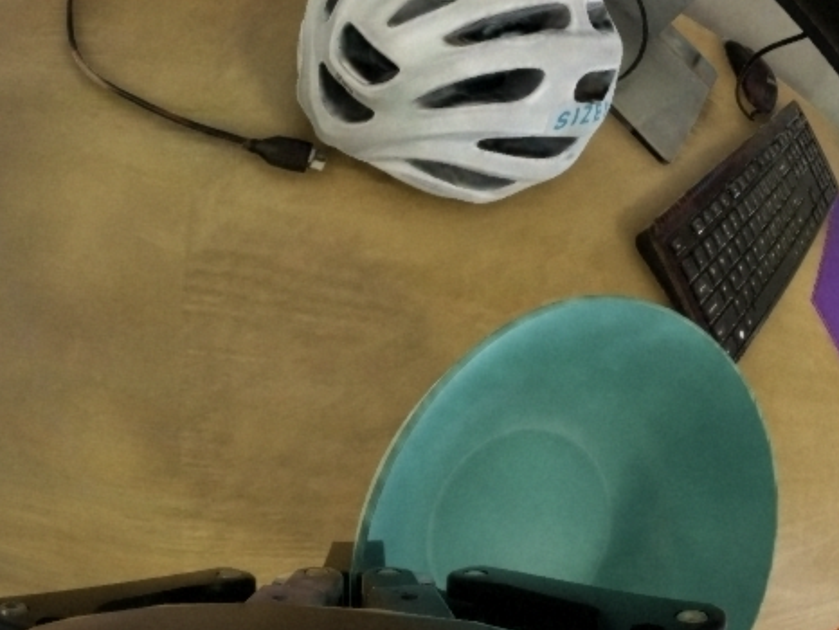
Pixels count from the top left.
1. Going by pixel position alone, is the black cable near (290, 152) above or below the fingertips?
above
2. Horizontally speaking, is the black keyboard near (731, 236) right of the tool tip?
yes
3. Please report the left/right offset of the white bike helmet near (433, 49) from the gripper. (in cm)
right by 3.4 centimetres
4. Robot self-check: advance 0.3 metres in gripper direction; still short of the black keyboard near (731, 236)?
no
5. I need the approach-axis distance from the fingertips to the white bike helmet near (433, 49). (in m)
0.039 metres
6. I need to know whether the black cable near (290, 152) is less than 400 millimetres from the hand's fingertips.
yes
